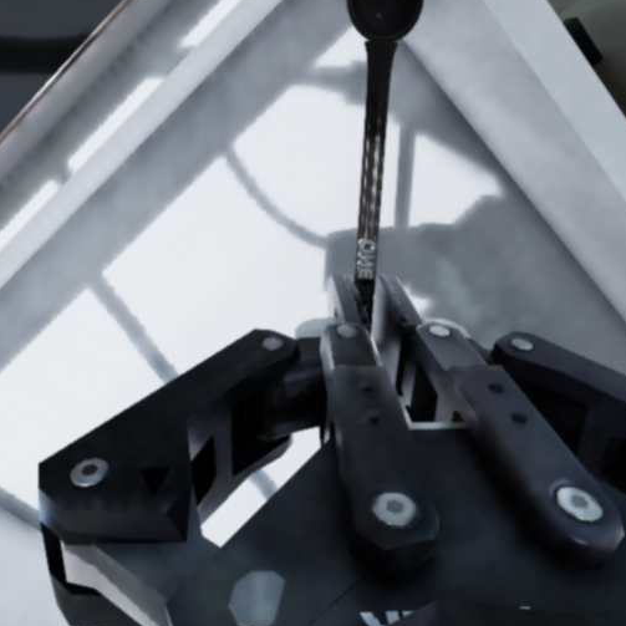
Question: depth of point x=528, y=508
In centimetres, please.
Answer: 7.9 centimetres

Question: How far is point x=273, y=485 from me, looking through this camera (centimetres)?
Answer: 29.4 centimetres

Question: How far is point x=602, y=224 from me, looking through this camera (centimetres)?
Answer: 17.7 centimetres

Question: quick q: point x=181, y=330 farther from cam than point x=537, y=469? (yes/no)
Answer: yes

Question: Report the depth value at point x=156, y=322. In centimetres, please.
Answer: 24.8 centimetres

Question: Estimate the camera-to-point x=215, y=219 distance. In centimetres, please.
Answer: 22.8 centimetres

